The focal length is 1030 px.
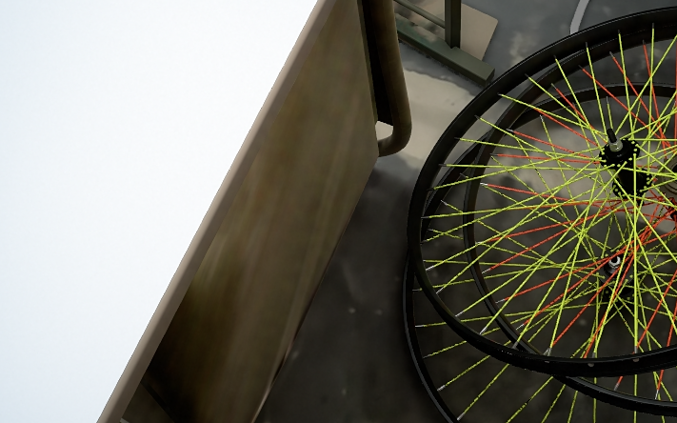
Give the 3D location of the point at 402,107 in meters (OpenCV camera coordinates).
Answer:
(0.079, -0.130, 1.276)

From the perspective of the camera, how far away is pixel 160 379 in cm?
87.4

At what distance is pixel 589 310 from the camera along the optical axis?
55.18 inches

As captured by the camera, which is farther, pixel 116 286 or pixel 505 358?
pixel 505 358

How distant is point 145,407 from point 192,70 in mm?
324

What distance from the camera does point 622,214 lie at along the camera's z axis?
1.447 meters

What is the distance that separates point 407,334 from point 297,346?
15.8 cm

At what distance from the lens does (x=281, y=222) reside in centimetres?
103.7

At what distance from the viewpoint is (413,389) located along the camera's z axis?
138.6cm

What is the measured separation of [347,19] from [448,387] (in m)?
0.588

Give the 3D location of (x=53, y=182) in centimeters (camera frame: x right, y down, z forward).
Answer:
(-19.9, -2.1, 73.3)

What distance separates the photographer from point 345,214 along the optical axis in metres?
1.281

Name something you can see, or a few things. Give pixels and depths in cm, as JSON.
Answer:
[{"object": "dark green metal stand", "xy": [446, 24], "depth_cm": 149.3}, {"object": "black bicycle wheel", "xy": [641, 182], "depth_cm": 125.1}]

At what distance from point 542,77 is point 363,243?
13.68 inches

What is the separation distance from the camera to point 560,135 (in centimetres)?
150.2

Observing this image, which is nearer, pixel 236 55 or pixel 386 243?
pixel 236 55

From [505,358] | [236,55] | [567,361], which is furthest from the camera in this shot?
[505,358]

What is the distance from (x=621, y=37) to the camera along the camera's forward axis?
4.739ft
